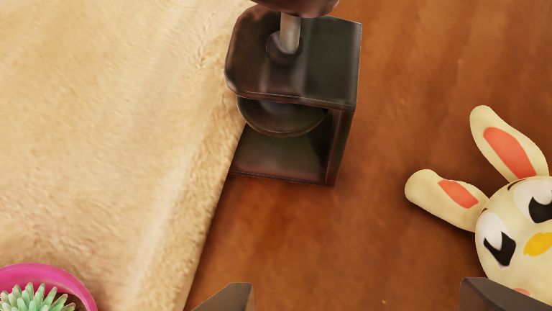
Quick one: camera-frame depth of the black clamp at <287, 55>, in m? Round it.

Its depth is about 0.24 meters.

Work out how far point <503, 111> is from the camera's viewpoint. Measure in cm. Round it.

Roughly 32 centimeters from the viewpoint.

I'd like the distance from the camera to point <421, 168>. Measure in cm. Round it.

It's roughly 30 centimeters from the lens.

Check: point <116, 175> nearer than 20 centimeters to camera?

no

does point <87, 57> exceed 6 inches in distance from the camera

yes

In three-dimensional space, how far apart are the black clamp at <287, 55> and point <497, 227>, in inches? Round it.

It comes to 4 inches.

